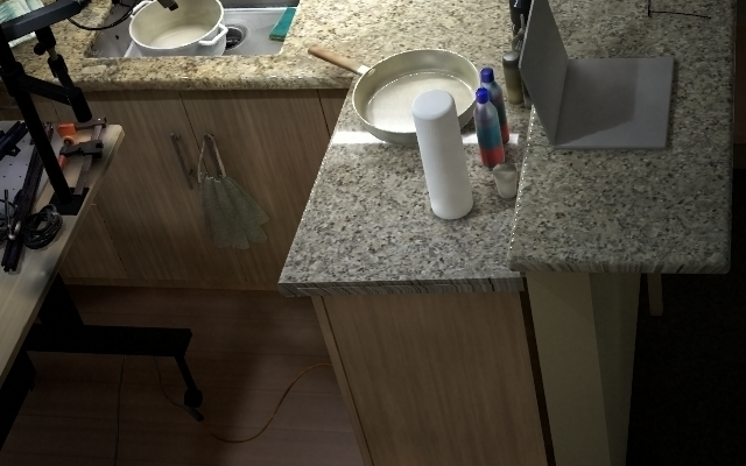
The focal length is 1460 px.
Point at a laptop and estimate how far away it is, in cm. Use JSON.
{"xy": [571, 110], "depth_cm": 296.6}
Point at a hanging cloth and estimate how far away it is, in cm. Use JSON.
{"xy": [224, 209], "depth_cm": 372.7}
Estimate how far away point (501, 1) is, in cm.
348.5
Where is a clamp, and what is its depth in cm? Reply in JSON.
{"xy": [90, 150], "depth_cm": 326.9}
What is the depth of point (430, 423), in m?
3.27
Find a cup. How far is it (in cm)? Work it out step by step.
Location: (508, 177)
Edges: (504, 162), (504, 197)
Apparent span = 197 - 162 = 35 px
True span ≈ 7.4 cm
Distance from the camera = focal length × true span / apparent span = 1460 × 7.4 / 35 = 308.7 cm
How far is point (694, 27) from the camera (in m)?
3.10
